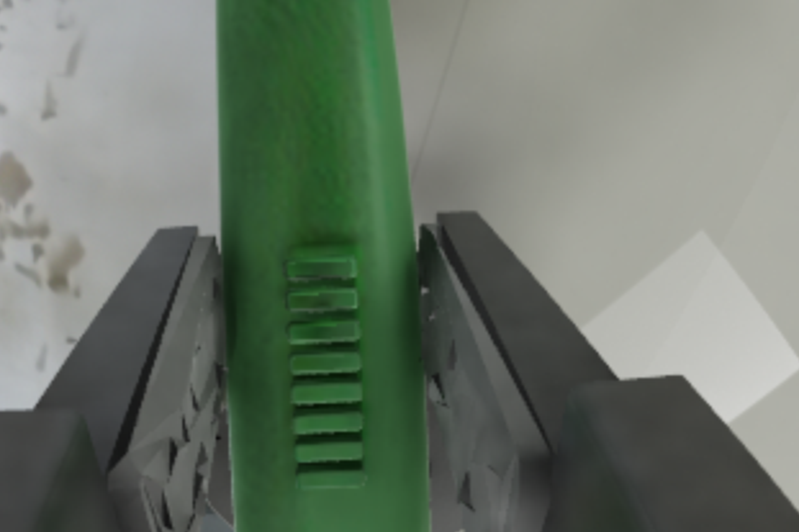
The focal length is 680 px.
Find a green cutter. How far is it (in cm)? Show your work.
Location: (309, 196)
Endpoints: (221, 263), (416, 254)
Apparent size = sqrt((416 - 221)**2 + (263 - 254)**2) = 195 px
Actual size ~ 1.9 cm
Depth = focal length * actual size / apparent size = 680 * 1.9 / 195 = 6.6 cm
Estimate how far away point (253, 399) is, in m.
0.067
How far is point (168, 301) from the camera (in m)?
0.055
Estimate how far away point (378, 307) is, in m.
0.065
